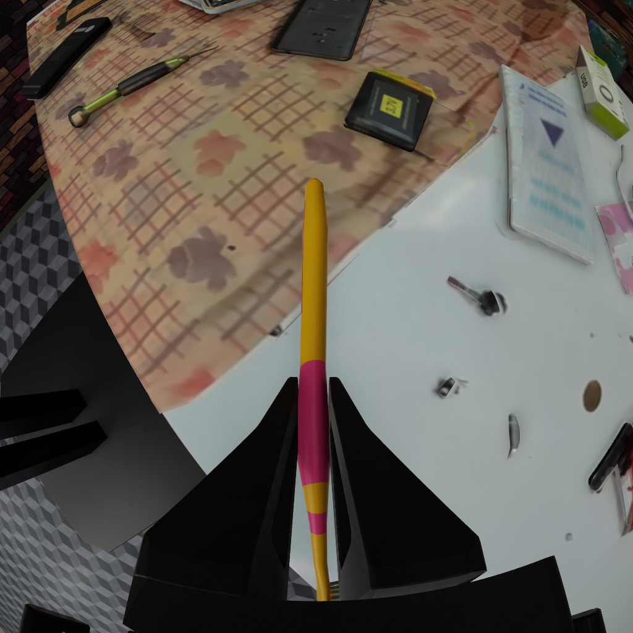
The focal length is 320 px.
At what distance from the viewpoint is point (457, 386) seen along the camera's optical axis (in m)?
0.164

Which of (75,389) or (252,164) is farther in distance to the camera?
(75,389)

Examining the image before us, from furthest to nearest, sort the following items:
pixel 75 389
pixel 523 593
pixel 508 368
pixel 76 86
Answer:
1. pixel 75 389
2. pixel 76 86
3. pixel 508 368
4. pixel 523 593

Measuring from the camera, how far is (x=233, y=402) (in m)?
0.162

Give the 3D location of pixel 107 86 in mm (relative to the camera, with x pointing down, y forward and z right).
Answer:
(-200, 186, -181)

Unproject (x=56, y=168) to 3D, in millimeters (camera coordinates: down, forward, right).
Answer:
(-117, 176, -206)

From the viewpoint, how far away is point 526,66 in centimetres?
19.7

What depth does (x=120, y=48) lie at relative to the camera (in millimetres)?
193

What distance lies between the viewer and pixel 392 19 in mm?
198

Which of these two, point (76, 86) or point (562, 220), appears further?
point (76, 86)

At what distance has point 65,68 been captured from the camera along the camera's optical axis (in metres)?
0.184

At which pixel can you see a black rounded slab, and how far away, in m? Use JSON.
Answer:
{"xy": [54, 68], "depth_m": 0.173}

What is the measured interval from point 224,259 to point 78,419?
2.492ft

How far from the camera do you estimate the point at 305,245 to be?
0.113 m

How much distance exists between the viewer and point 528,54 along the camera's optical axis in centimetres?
20.0

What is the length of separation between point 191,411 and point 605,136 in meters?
0.429

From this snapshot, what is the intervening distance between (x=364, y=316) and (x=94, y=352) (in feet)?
2.408

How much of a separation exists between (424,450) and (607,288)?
0.620 feet

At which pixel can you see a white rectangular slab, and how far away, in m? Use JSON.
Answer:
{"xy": [536, 115], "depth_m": 0.178}
